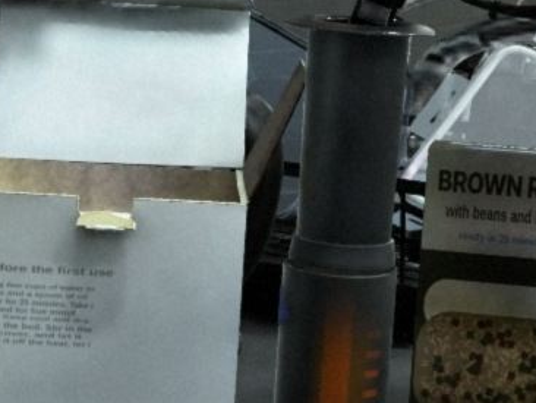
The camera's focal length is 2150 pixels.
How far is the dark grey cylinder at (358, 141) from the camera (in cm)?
118.0
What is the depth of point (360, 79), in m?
1.15
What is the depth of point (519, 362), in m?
1.33
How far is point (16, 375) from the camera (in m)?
1.18
